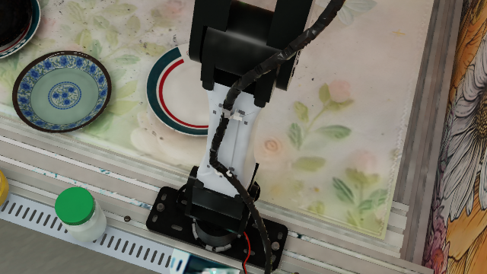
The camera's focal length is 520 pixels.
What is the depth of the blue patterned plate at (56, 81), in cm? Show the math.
Actual size ≈ 15.4 cm
Edge pixels: (12, 92), (111, 92)
Apparent size = 111 − 12 = 99 px
Depth = focal length × actual size ÷ apparent size = 520 × 15.4 ÷ 99 = 80.9 cm
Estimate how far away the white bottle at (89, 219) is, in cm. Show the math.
Actual size ≈ 5.0 cm
Edge pixels: (70, 232), (102, 211)
Apparent size = √((102 − 70)² + (232 − 211)²) = 38 px
Depth = focal length × actual size ÷ apparent size = 520 × 5.0 ÷ 38 = 68.4 cm
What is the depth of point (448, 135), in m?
0.903
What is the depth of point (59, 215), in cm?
66.3
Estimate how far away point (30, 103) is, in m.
0.832
